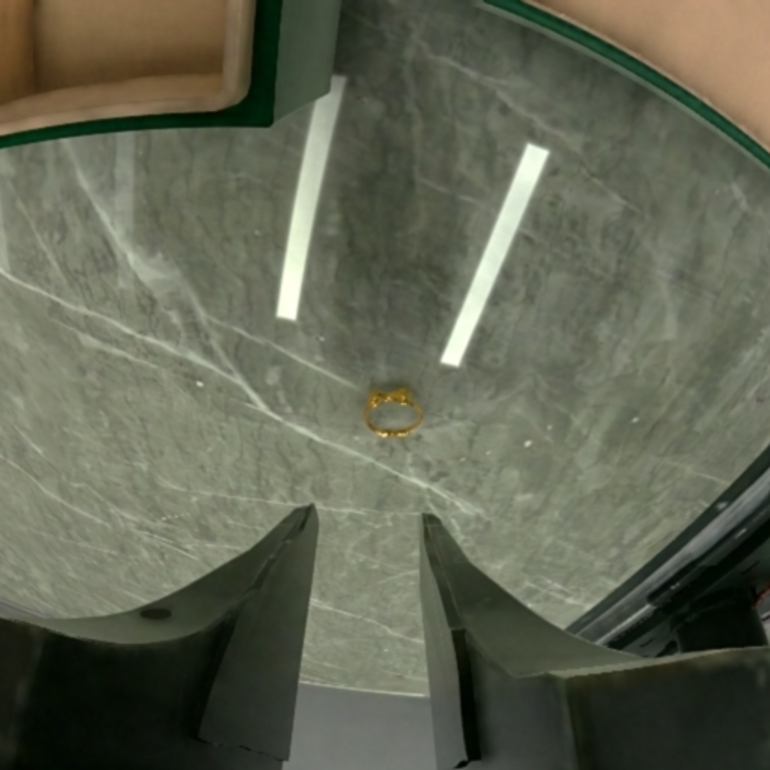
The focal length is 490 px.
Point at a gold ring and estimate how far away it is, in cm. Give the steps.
Location: (375, 400)
Opposite edges: (364, 412), (422, 412)
Size in pixels = 422 − 364 = 58 px
Physical size ≈ 2.0 cm
Distance = focal length × physical size ÷ size in pixels = 490 × 2.0 ÷ 58 = 16.9 cm
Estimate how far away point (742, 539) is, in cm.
23.8
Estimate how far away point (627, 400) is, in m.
0.172
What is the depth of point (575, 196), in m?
0.120
